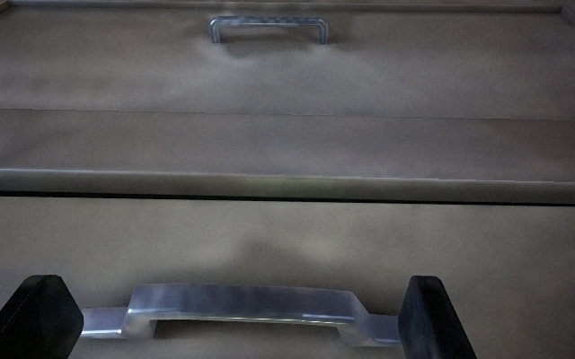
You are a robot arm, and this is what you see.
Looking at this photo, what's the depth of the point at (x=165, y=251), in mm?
151 mm.
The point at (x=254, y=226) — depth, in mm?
160 mm.
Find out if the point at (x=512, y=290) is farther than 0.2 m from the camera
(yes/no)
No.
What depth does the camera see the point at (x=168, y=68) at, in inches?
10.8 in.
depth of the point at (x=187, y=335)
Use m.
0.127 m.
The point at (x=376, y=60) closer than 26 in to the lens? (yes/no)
Yes.
